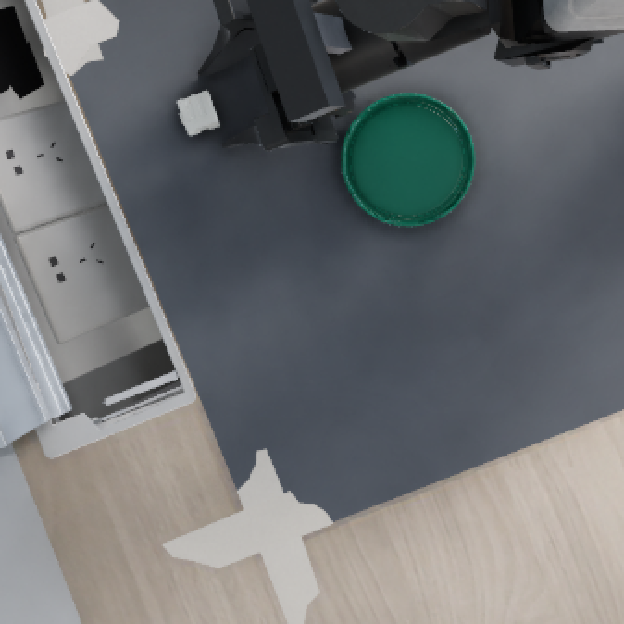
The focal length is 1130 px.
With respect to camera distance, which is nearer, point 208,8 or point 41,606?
point 41,606

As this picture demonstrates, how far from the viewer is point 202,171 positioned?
781 mm

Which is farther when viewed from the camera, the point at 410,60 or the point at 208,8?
the point at 208,8

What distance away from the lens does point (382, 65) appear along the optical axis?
0.661m

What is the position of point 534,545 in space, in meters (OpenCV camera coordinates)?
(0.153, 0.160, 0.799)

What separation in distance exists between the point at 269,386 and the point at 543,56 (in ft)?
0.984

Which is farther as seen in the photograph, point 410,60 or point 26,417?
point 26,417

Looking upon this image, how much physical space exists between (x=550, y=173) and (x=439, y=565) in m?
0.282

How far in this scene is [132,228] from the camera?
785mm

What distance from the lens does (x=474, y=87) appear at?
77.4 cm

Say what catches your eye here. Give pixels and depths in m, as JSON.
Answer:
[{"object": "round green tray", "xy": [428, 152], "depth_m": 0.774}]

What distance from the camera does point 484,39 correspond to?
30.38 inches

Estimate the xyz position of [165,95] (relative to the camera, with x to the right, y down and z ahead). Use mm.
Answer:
(-102, -151, 777)

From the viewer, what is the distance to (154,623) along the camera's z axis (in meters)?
0.806

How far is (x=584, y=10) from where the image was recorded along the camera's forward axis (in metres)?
0.562

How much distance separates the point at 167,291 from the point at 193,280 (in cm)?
2.0

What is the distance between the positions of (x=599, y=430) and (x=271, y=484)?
0.752 feet

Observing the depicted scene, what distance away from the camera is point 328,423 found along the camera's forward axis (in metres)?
0.793
